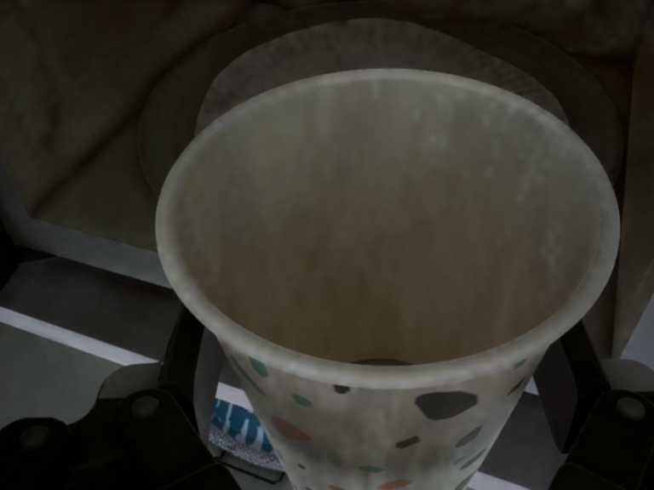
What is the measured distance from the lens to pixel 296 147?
0.16 metres

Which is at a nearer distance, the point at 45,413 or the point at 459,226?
the point at 459,226

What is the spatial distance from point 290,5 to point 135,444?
475mm

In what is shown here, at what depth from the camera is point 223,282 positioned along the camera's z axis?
149 millimetres

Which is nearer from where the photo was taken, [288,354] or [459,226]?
[288,354]

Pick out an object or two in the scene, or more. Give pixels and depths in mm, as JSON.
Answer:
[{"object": "cup", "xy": [389, 345], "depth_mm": 213}]

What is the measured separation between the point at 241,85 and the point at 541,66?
213mm

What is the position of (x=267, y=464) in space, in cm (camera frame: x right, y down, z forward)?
(-7.7, 28.8, 82.1)

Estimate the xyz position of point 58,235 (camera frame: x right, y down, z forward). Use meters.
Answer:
(-0.149, -0.005, 0.352)

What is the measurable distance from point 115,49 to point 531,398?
32.4cm

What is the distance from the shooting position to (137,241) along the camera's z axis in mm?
334

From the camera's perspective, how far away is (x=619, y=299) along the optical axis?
28.7 cm

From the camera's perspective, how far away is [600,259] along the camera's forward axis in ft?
0.35

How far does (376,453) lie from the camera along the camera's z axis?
0.400ft

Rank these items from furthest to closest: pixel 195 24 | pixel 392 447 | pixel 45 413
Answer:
pixel 45 413, pixel 195 24, pixel 392 447

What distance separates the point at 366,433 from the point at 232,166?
0.224 feet

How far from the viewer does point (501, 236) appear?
16.0 centimetres

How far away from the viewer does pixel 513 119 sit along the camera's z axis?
0.14 m
